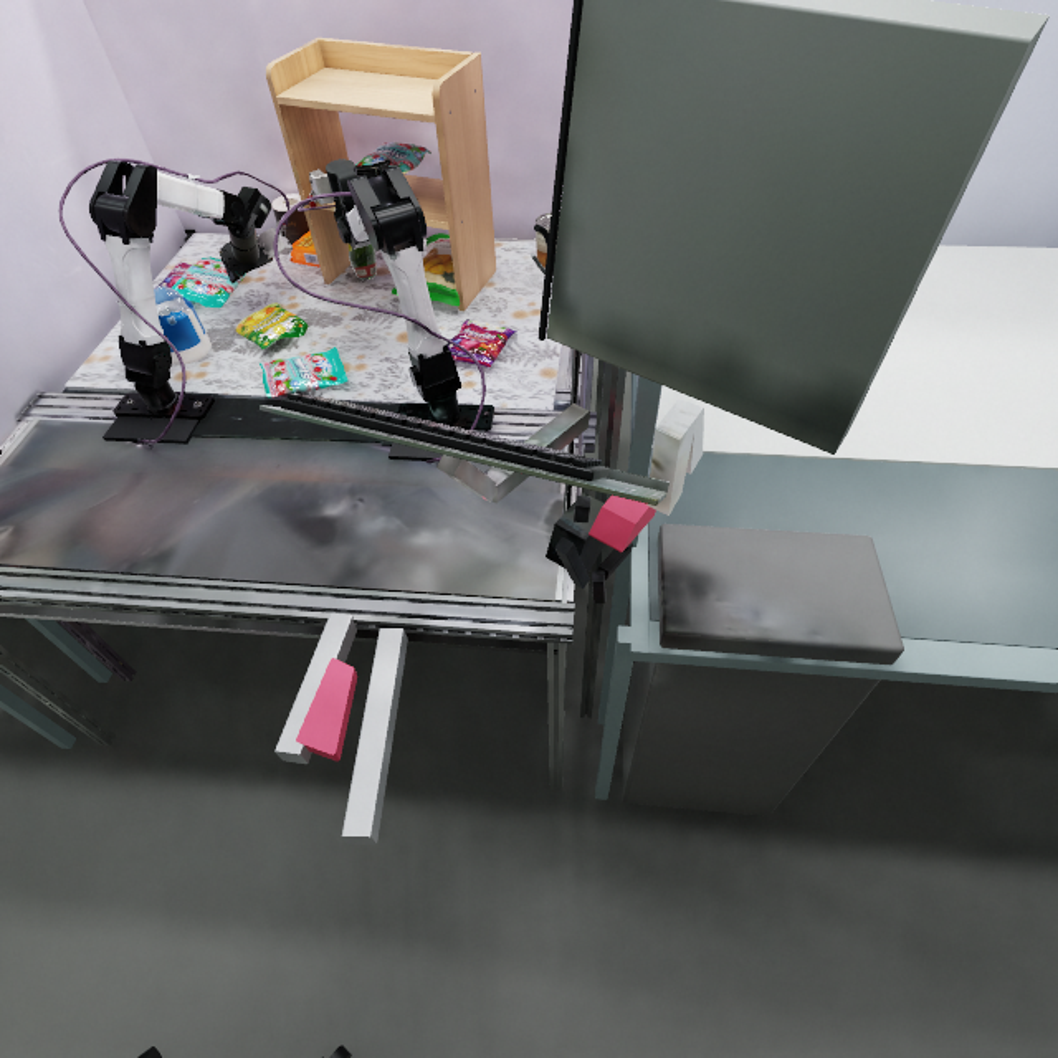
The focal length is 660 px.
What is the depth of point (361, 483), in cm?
127.4
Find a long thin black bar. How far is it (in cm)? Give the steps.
Pixel: (407, 425)
Edge pixels: (287, 398), (608, 473)
Size in pixels = sqrt((608 - 287)**2 + (473 - 398)**2) = 330 px
True size ~ 37.5 cm
Distance from the camera = focal length * true size / size in pixels = 660 * 37.5 / 330 = 75.0 cm
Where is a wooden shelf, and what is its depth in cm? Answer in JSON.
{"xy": [457, 204], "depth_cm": 145.2}
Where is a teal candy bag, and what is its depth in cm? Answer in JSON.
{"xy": [402, 156], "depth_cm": 149.6}
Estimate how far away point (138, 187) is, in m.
1.19
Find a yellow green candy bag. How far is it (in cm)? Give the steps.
Pixel: (271, 316)
Edge pixels: (241, 336), (297, 315)
Size in pixels = sqrt((297 - 241)**2 + (336 - 315)**2) = 60 px
True size ~ 13.9 cm
Distance from the camera = focal length * true size / size in pixels = 660 * 13.9 / 60 = 152.9 cm
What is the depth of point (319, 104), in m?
1.38
